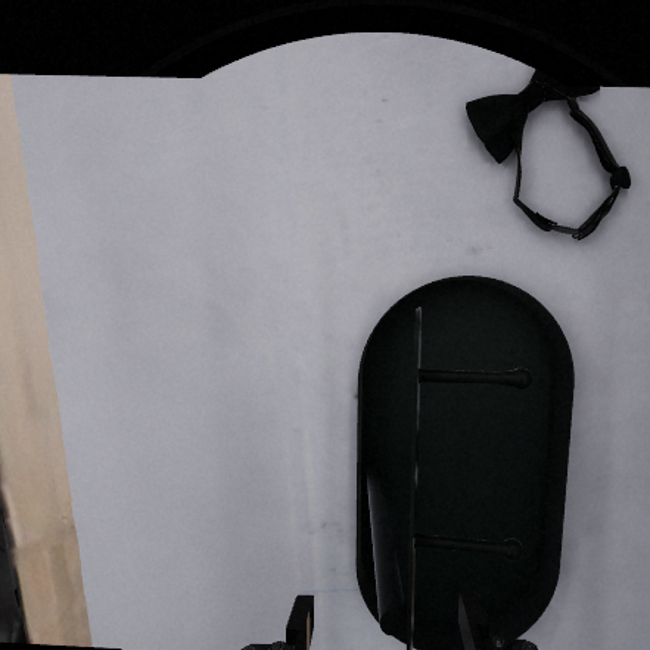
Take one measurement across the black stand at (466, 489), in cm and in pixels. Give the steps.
Real size ~ 16.3 cm
Edge pixels: (356, 482), (565, 496)
Size in pixels = sqrt((565 - 356)**2 + (496 - 482)**2) = 209 px
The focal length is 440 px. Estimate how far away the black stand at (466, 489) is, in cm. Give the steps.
Distance = focal length * real size / size in pixels = 440 * 16.3 / 209 = 34.3 cm
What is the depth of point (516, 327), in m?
0.34
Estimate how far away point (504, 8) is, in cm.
1.4
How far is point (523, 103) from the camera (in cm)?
30.9
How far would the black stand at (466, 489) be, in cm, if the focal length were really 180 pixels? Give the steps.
Distance = focal length * real size / size in pixels = 180 * 16.3 / 209 = 14.0 cm
